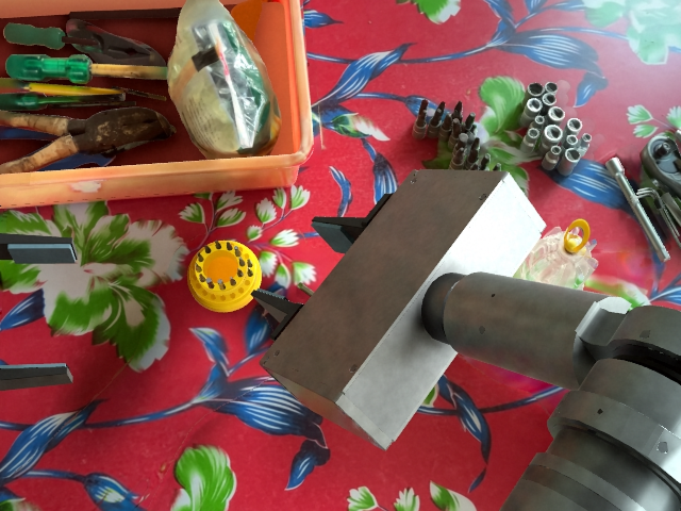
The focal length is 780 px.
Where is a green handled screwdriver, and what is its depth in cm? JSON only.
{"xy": [81, 69], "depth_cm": 62.8}
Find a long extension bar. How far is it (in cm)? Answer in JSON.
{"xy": [626, 186], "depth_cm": 61.7}
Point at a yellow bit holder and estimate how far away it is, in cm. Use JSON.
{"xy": [210, 269], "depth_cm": 59.0}
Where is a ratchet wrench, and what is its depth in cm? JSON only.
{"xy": [658, 153], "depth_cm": 61.6}
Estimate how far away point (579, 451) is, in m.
0.262
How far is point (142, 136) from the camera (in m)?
0.613
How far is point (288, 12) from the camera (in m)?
0.628
